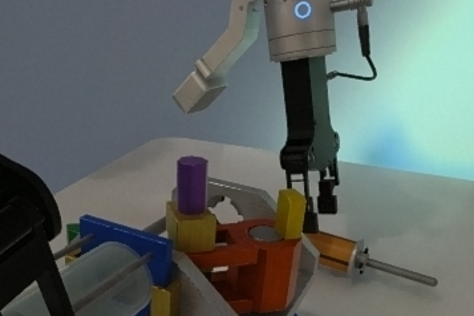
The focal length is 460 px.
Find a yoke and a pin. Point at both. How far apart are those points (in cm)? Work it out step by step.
Yoke: at (260, 275), depth ≈ 22.5 cm
Pin: at (189, 203), depth ≈ 20.6 cm
Difference across the image ≈ 4.8 cm
Depth difference = 22.5 − 20.6 = 1.9 cm
Distance = √(difference across the image² + depth difference²) = √(4.8² + 1.9²) = 5.2 cm
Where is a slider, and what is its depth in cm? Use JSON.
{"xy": [198, 234], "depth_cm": 20.8}
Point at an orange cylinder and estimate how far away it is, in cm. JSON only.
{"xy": [351, 252], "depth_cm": 42.4}
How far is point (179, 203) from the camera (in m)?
0.209
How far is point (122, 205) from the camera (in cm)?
55.9
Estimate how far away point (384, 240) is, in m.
0.525
